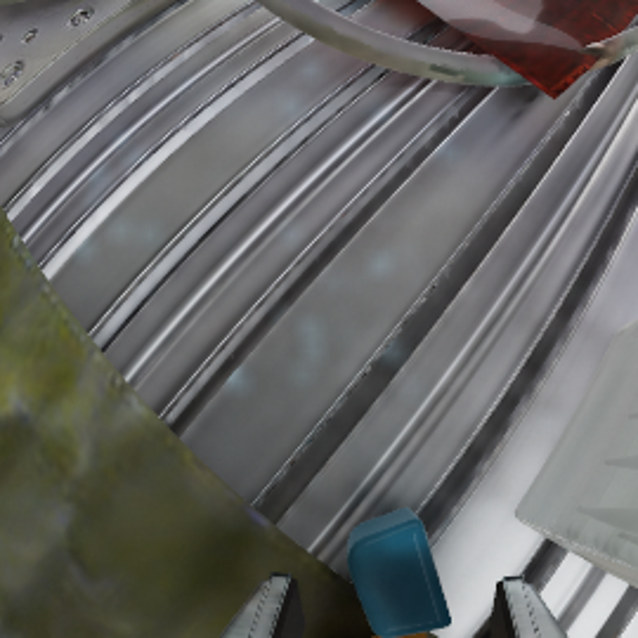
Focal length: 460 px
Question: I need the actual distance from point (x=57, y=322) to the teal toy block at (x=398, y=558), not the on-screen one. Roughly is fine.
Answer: Approx. 14cm.

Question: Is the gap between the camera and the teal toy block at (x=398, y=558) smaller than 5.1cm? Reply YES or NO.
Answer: NO.

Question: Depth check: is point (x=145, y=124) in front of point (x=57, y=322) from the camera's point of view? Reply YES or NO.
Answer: NO.

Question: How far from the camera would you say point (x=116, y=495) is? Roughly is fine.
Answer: Approx. 14cm.

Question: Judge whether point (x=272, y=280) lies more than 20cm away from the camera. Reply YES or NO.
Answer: NO.

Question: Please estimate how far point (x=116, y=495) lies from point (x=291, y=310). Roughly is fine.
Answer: Approx. 9cm.

